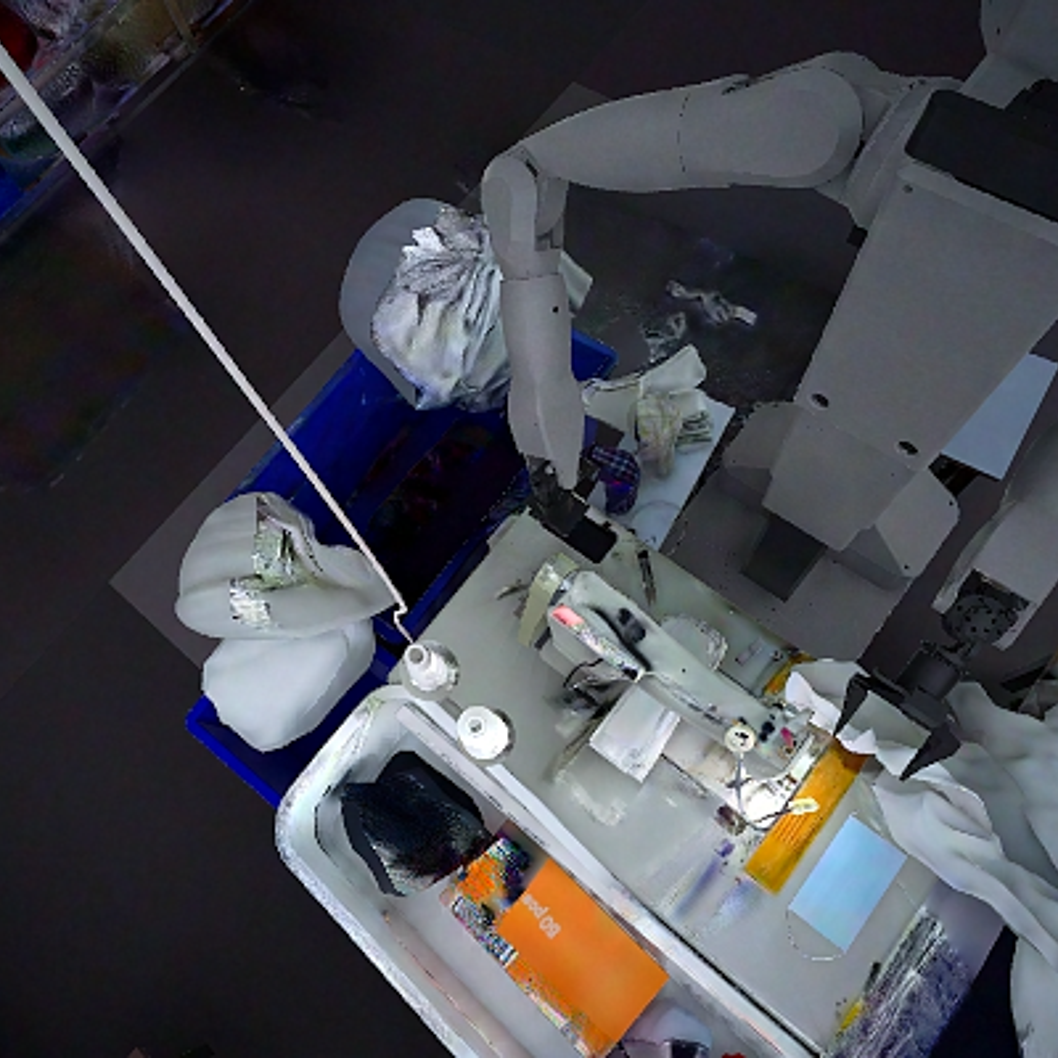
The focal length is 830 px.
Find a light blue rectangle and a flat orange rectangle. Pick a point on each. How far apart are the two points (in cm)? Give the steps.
Light blue rectangle: at (837, 908), depth ≈ 125.4 cm
Flat orange rectangle: at (577, 956), depth ≈ 131.3 cm
Gap in the image plane ≈ 39.6 cm
Depth gap = 131.3 - 125.4 = 5.9 cm
Straight-line distance = √(gap in the image plane² + depth gap²) = √(39.6² + 5.9²) = 40.0 cm
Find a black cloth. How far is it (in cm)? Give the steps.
Position in the image: (427, 805)
Opposite edges: (380, 772), (446, 876)
Apparent span = √((446 - 380)² + (876 - 772)²) = 123 px
Physical span ≈ 22.2 cm
Depth = focal length × physical span / apparent span = 830 × 22.2 / 123 = 149.8 cm
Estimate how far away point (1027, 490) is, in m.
1.061
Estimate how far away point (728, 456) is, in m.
1.920
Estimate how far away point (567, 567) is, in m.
1.317
